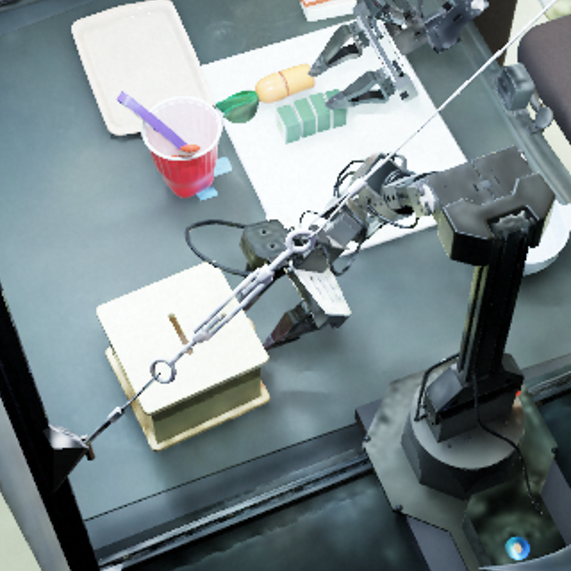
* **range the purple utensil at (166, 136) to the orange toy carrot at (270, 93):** 0.19 meters.
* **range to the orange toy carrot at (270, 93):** 1.71 meters.
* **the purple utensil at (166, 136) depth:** 1.59 meters.
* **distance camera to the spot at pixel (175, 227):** 1.64 meters.
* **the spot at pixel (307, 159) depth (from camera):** 1.69 meters.
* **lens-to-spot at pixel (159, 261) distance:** 1.61 meters.
